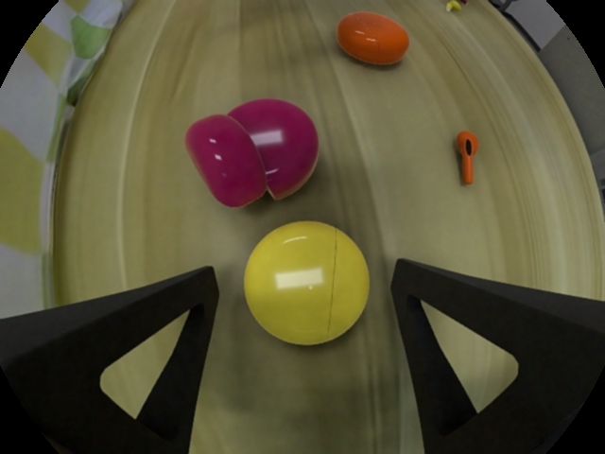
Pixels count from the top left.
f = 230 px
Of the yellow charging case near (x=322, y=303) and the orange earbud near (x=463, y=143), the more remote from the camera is the orange earbud.
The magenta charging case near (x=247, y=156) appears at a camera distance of 7.4 cm.
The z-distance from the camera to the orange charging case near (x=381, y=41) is 9.8 cm.
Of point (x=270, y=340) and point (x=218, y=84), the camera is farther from point (x=218, y=84).
